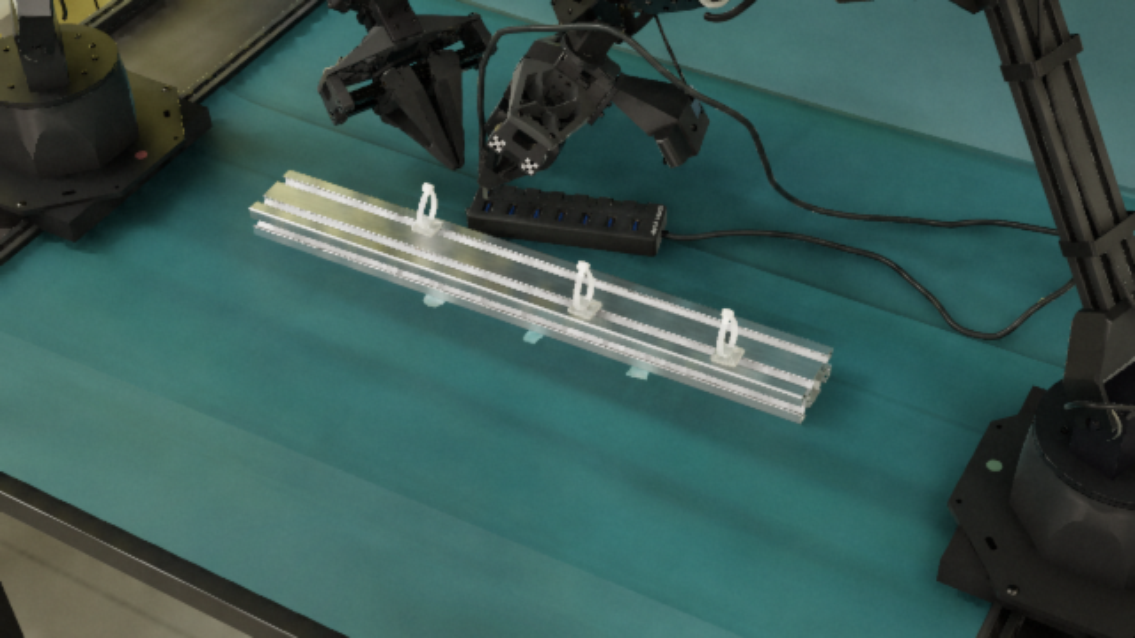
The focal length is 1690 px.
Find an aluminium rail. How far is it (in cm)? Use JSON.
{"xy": [410, 261], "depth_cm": 136.0}
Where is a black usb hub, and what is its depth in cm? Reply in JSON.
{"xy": [649, 220], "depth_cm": 140.1}
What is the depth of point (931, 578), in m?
1.142
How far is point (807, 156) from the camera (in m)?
1.490
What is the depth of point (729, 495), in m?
1.204
